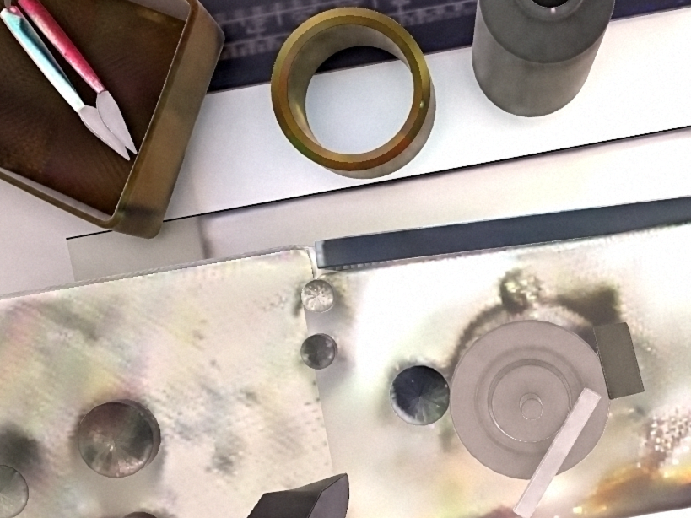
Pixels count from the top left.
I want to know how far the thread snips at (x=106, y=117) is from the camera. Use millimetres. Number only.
505

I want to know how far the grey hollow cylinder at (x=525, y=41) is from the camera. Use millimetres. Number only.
373

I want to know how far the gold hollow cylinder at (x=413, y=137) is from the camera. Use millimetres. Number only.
461

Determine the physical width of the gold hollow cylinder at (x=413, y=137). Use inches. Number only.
3

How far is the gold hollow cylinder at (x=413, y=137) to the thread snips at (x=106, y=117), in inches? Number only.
7

